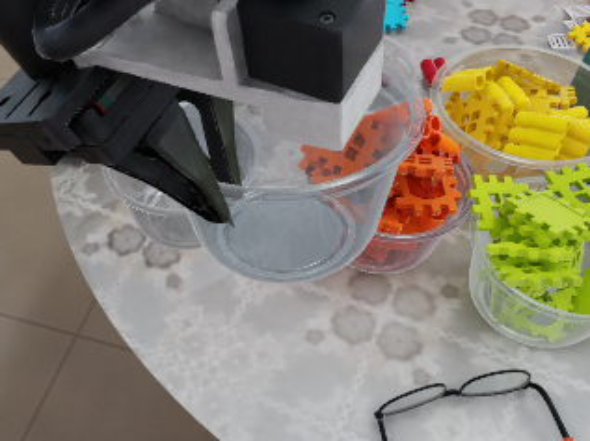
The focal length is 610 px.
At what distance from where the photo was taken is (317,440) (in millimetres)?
467

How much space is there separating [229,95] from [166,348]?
1.221 ft

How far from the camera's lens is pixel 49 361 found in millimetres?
1282

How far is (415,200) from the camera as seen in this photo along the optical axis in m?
0.498

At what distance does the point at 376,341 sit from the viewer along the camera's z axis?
20.75 inches

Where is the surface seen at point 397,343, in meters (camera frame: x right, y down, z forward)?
(0.085, 0.106, 0.527)

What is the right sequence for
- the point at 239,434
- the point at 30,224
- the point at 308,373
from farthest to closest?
the point at 30,224 > the point at 308,373 > the point at 239,434

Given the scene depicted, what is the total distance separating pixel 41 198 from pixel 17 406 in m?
0.601

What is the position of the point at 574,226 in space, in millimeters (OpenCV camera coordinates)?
(204, 6, 479)

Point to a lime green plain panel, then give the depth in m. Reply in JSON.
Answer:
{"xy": [533, 207], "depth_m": 0.493}

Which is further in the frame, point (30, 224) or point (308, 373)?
point (30, 224)

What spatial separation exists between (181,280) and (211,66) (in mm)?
398

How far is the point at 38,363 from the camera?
1277 mm

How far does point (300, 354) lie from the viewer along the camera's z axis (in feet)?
1.685

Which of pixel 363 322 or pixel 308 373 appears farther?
pixel 363 322

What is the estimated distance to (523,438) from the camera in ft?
1.579

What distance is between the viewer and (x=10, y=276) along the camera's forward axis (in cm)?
141.9

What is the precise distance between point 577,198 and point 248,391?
0.310m
